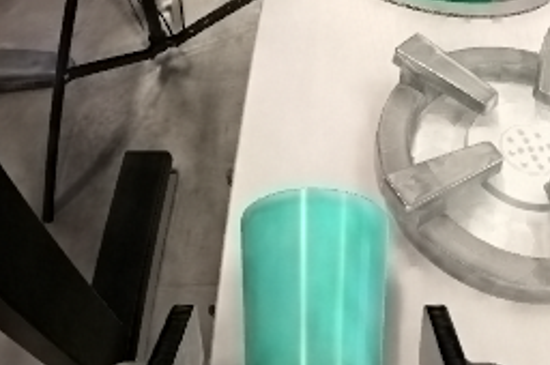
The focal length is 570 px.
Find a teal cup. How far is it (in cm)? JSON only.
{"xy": [310, 359], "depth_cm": 14.8}
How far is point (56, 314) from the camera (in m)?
0.44
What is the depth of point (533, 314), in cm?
19.8
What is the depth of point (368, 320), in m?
0.16
